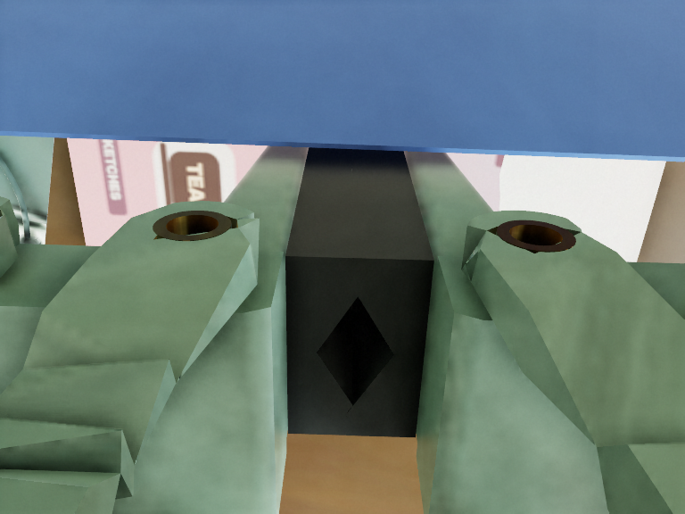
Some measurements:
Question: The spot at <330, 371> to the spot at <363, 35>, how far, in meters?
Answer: 0.055 m

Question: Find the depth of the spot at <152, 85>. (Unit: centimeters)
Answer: 8.4 cm

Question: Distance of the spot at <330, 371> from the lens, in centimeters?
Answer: 6.2 cm

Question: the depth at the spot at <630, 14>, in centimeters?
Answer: 9.9 cm

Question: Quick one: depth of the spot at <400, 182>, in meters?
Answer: 0.076 m

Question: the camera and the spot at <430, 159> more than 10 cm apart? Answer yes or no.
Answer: no

